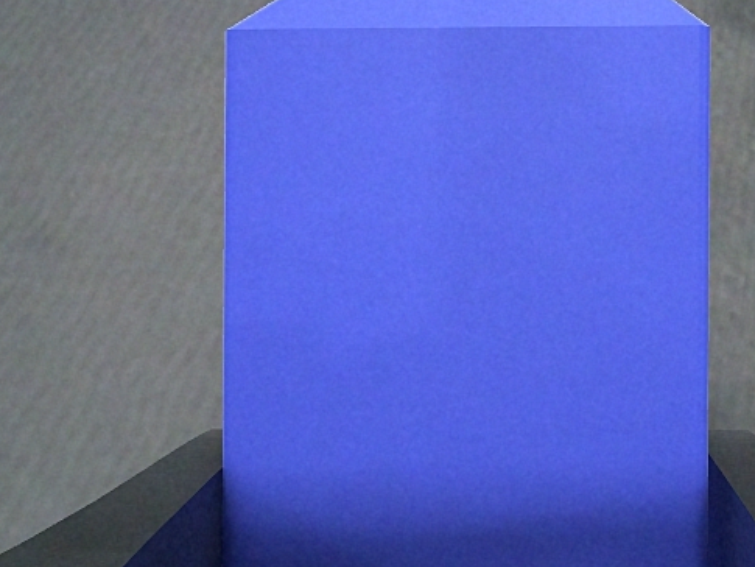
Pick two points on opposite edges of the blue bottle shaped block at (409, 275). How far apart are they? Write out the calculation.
Physical size ≈ 4.5 cm
Endpoints: (224, 274), (708, 277)
Size in the image = √((708 − 224)² + (277 − 274)²) = 484 px
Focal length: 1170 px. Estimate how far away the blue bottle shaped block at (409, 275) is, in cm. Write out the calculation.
Depth = focal length × physical size ÷ size in the image = 1170 × 4.5 ÷ 484 = 10.9 cm
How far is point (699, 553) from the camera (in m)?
0.107
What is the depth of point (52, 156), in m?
0.301
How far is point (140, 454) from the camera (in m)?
0.256
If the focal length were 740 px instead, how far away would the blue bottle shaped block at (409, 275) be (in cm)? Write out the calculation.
Depth = focal length × physical size ÷ size in the image = 740 × 4.5 ÷ 484 = 6.9 cm
